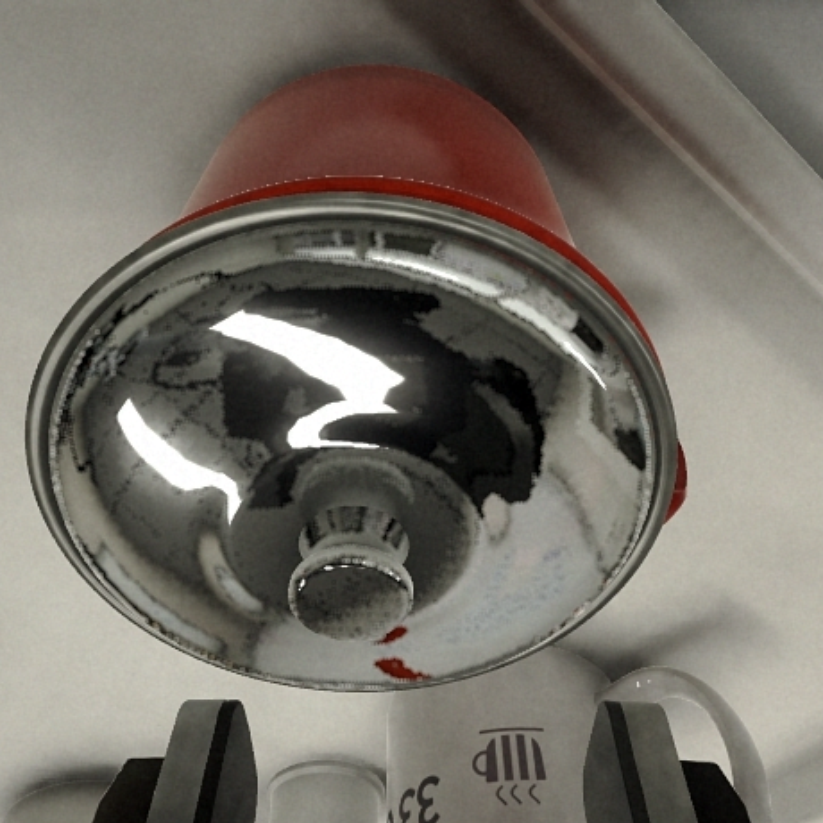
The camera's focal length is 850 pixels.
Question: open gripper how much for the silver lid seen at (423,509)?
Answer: 92 millimetres

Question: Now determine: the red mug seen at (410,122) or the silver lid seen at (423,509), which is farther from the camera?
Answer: The red mug

